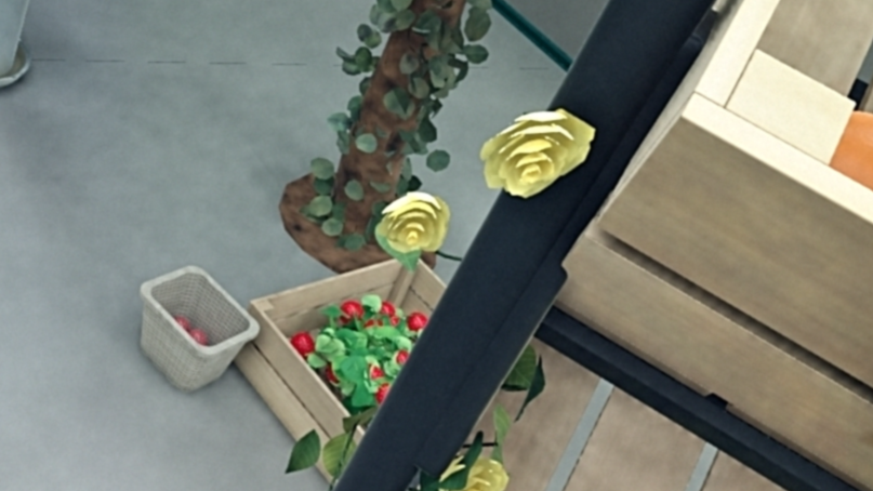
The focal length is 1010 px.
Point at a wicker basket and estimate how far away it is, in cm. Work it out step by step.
Pixel: (186, 295)
Opposite edges: (144, 283), (227, 365)
Size in the image = sqrt((227 - 144)^2 + (365 - 283)^2) = 117 px
Physical size ≈ 20.6 cm
Distance from the camera = focal length * physical size / size in the image = 1010 * 20.6 / 117 = 177.8 cm
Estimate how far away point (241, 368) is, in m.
1.883
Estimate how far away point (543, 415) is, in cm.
64.2
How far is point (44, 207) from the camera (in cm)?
205.4
